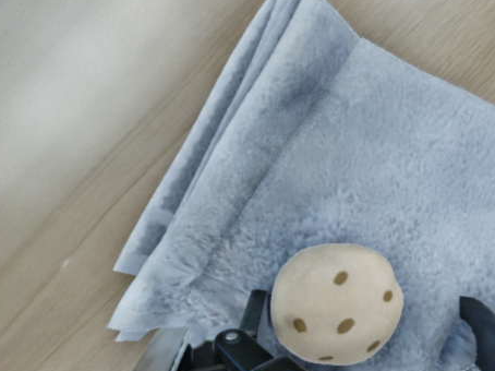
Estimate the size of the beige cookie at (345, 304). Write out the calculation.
Actual size ≈ 5.0 cm
Opposite edges: (270, 304), (403, 304)
Size in the image = 403 − 270 = 133 px
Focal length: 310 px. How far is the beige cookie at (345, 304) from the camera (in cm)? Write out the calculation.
Distance from the camera = focal length × actual size ÷ size in the image = 310 × 5.0 ÷ 133 = 11.7 cm
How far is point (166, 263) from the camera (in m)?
0.133
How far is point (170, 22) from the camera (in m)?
0.168
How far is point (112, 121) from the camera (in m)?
0.167
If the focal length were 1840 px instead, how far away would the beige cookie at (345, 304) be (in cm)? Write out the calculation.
Distance from the camera = focal length × actual size ÷ size in the image = 1840 × 5.0 ÷ 133 = 69.2 cm
